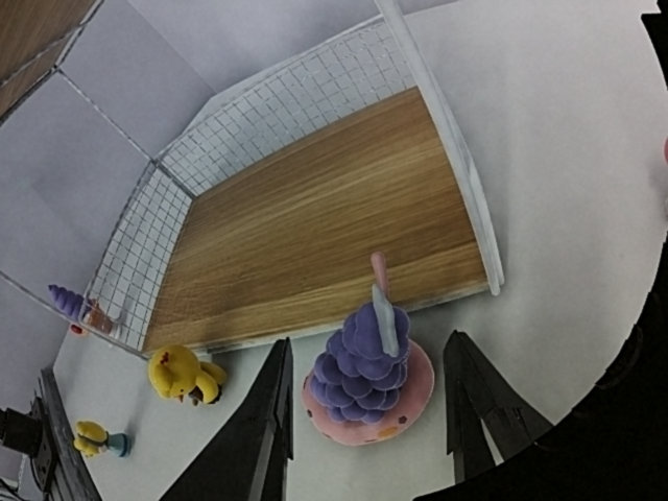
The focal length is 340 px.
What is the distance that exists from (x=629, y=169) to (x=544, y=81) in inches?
4.22

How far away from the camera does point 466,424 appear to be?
3.61 inches

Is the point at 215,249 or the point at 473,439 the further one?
the point at 215,249

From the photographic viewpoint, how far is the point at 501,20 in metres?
0.275

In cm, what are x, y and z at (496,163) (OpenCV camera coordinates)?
(10.2, -5.5, 19.0)

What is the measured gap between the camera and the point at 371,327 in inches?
3.78

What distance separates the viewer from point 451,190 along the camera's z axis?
0.178 m

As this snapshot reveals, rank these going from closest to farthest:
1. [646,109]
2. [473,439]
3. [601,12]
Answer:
[473,439] < [646,109] < [601,12]

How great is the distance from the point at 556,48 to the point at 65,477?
0.701 m

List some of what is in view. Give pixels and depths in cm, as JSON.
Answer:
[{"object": "yellow toy", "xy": [197, 378], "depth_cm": 18.7}, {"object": "white wire shelf", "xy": [399, 147], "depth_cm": 22.2}]

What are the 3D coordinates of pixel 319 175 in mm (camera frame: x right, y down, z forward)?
(-11, -57, 253)

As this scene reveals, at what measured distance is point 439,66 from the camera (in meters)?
0.281

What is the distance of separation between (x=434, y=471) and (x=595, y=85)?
0.268 metres

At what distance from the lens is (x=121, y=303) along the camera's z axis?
15.18 inches

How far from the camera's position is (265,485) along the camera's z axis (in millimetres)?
83

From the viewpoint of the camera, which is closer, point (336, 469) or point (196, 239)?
point (336, 469)

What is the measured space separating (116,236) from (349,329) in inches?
24.96

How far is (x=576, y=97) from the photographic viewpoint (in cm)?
17.7
